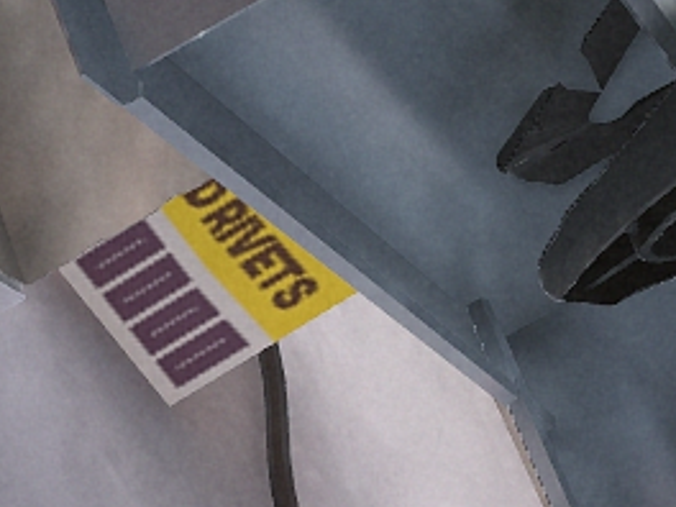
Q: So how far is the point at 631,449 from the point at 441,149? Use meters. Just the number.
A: 0.065
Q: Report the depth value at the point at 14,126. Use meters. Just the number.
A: 0.514
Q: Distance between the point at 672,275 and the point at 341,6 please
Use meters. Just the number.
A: 0.066
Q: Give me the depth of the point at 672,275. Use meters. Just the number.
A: 0.343
